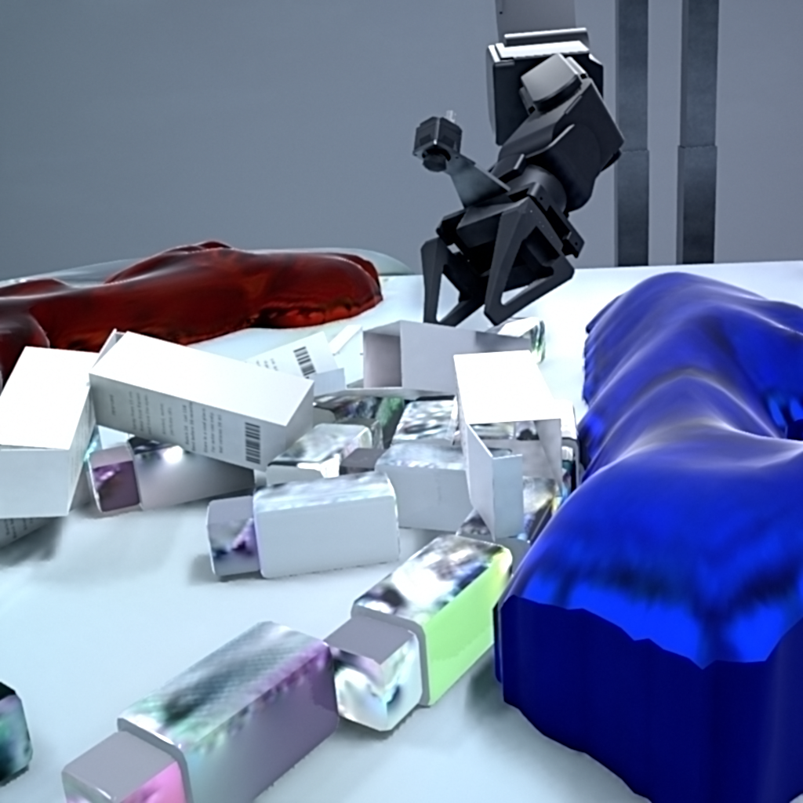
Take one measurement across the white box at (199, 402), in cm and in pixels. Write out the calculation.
Real size: about 6.1 cm
Edges: (187, 450), (212, 353)
Size in pixels = sqrt((212 - 187)^2 + (450 - 353)^2) = 100 px
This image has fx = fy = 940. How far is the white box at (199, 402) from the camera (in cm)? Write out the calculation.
Distance from the camera = focal length * real size / size in pixels = 940 * 6.1 / 100 = 57.3 cm
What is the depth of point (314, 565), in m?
0.476
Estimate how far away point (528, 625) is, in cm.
33.7
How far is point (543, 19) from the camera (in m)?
1.060
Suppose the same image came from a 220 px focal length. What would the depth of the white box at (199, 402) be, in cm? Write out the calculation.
Distance from the camera = focal length * real size / size in pixels = 220 * 6.1 / 100 = 13.4 cm
